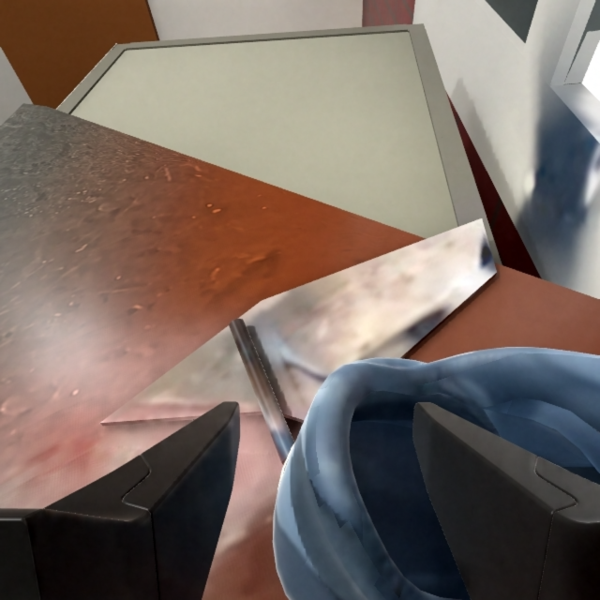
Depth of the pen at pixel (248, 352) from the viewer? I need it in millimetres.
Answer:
around 236 millimetres
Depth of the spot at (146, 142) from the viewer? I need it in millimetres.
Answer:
around 418 millimetres
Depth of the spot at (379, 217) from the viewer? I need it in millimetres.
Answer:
around 368 millimetres
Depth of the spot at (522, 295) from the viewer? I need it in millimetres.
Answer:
around 270 millimetres
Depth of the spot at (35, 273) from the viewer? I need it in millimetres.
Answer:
around 307 millimetres
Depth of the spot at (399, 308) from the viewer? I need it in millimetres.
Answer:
around 262 millimetres
